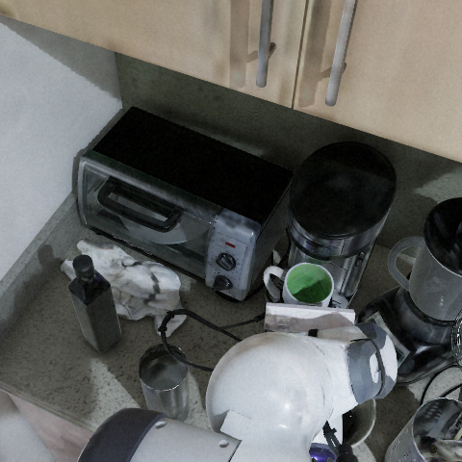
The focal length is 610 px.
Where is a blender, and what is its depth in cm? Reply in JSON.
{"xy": [457, 240], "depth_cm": 94.6}
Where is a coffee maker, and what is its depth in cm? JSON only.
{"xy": [333, 205], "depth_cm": 99.5}
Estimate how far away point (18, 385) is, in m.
1.125
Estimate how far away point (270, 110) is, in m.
1.176
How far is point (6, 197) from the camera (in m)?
1.062
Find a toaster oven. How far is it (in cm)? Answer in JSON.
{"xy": [182, 203], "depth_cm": 112.6}
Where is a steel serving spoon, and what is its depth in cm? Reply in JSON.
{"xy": [461, 451], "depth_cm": 89.7}
